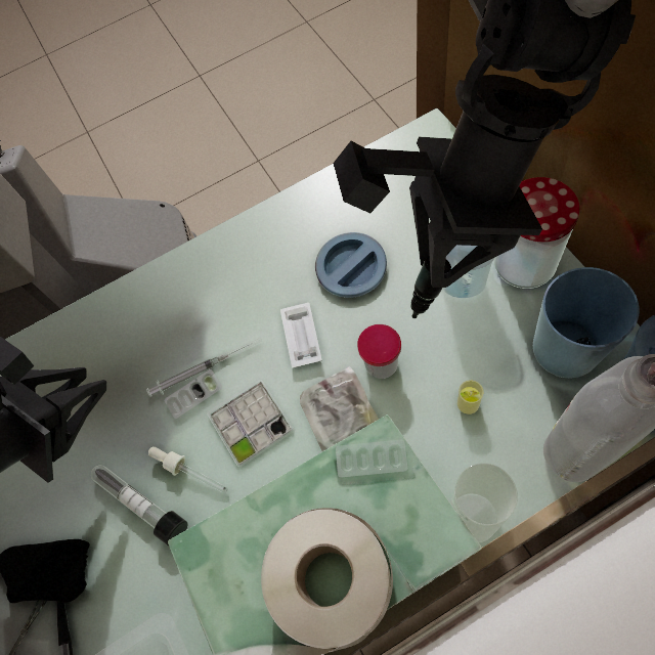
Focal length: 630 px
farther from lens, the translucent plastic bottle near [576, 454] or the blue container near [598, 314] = The blue container
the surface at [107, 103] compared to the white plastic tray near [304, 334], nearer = The white plastic tray near [304, 334]
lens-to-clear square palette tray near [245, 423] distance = 73.6 cm
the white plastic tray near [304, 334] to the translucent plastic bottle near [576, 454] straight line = 33.9 cm
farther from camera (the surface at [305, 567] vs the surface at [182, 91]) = The surface at [182, 91]
